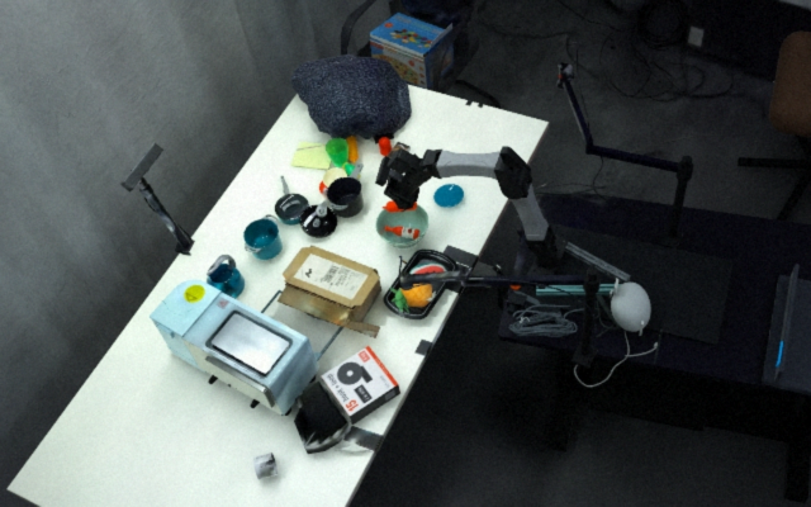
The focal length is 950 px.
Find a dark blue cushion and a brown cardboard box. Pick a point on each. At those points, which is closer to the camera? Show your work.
Dark blue cushion: pixel (375, 86), depth: about 327.1 cm
Brown cardboard box: pixel (336, 278), depth: about 282.0 cm
Comparison: 282.0 < 327.1
Closer: brown cardboard box
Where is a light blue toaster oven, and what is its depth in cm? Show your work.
Position in the image: (195, 330)
Opposite edges: (170, 292), (315, 378)
Size in the image = sqrt((315 - 170)^2 + (378 - 292)^2) = 169 px
Physical size: about 48.8 cm
Distance = focal length * physical size / size in the image = 950 * 48.8 / 169 = 274.3 cm
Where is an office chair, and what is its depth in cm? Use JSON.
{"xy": [454, 12], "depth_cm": 405.6}
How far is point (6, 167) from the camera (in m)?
2.634
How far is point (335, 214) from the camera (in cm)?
309.3
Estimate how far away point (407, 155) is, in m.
2.733
